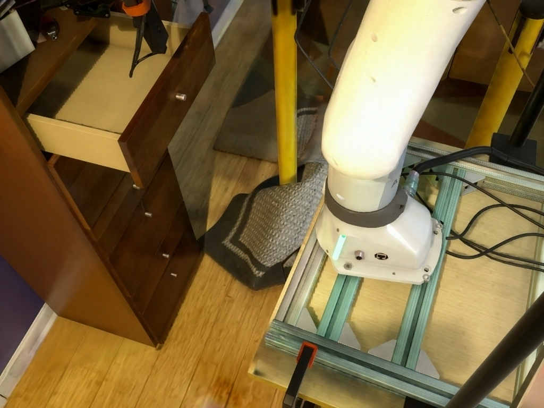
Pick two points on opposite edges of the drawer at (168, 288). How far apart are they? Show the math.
Physical size ≈ 35.3 cm
Endpoints: (149, 330), (194, 234)
Apparent size = √((194 - 149)² + (330 - 234)²) = 106 px
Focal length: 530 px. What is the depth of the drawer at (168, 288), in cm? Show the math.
Distance from the camera = focal length · physical size / apparent size = 530 · 35.3 / 106 = 176.5 cm
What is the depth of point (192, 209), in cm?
209.5
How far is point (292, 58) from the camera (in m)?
1.396
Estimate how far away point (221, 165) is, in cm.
221.4
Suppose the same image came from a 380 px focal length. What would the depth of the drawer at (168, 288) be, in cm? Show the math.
Distance from the camera = focal length · physical size / apparent size = 380 · 35.3 / 106 = 126.5 cm
